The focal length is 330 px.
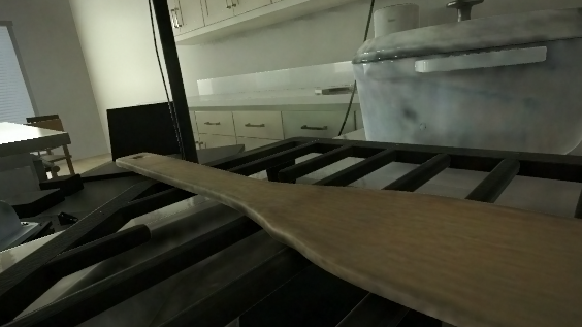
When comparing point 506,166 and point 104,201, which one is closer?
point 506,166

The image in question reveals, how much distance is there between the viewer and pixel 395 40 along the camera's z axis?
0.958ft

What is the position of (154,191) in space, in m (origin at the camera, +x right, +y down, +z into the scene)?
(-0.084, 0.017, 0.202)

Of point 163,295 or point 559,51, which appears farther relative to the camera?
point 559,51

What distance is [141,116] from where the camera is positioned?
4.316 feet

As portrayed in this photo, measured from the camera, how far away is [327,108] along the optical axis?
5.003 feet

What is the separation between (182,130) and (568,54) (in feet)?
2.180

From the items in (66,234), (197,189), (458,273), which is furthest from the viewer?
(197,189)

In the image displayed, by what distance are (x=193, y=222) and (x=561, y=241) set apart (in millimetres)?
219

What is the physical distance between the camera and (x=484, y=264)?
3.08 inches

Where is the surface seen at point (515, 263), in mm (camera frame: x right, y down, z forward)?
(54, 24, 77)

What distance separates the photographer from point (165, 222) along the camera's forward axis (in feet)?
0.806

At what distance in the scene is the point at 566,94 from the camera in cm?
25.7

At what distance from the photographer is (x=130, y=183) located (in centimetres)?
102.6

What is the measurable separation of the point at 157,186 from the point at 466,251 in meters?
0.177

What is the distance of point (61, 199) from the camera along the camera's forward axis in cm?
91.3

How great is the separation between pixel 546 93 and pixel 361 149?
157 mm
